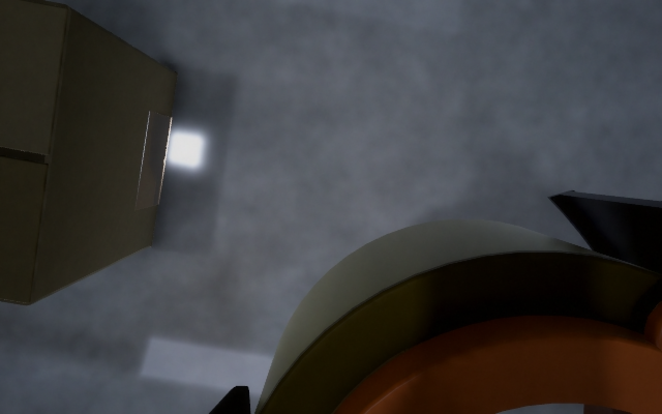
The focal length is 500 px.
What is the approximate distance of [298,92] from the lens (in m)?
0.271

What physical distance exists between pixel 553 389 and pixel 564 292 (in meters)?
0.016

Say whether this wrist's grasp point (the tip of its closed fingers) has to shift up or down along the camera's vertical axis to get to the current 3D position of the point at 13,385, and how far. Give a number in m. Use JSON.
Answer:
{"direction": "down", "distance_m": 0.058}

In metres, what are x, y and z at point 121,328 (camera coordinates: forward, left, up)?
(0.280, 0.118, -0.069)

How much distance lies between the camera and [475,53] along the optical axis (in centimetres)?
27.1

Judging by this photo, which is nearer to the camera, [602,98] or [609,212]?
[609,212]

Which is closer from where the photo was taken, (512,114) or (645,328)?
(645,328)

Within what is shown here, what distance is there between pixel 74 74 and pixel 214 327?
164 millimetres

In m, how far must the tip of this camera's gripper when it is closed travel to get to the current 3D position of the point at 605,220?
0.076

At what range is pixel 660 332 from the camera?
68mm

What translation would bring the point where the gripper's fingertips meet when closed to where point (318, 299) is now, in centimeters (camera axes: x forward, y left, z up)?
(0.1, 0.1, 2.3)

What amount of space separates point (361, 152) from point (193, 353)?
0.485 feet

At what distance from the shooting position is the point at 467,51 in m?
0.270

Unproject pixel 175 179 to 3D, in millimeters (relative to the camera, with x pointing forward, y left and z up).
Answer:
(273, 86, 15)

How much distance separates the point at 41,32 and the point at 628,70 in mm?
281

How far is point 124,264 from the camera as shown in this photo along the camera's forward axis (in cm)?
27.7

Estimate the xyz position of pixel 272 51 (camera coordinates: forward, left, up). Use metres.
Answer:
(0.268, 0.032, 0.084)

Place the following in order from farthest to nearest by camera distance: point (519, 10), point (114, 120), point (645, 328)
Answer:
point (519, 10), point (114, 120), point (645, 328)

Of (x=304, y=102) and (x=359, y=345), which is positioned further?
(x=304, y=102)

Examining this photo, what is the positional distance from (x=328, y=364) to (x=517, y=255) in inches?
1.36

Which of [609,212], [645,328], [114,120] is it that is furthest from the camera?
[114,120]

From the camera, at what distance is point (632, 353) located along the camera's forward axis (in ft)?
0.224

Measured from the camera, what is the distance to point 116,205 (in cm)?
21.6

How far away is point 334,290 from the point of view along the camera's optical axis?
10.0 cm

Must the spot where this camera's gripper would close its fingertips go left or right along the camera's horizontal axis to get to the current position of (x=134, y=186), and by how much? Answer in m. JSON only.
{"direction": "left", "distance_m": 0.091}

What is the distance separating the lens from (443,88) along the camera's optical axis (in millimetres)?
272
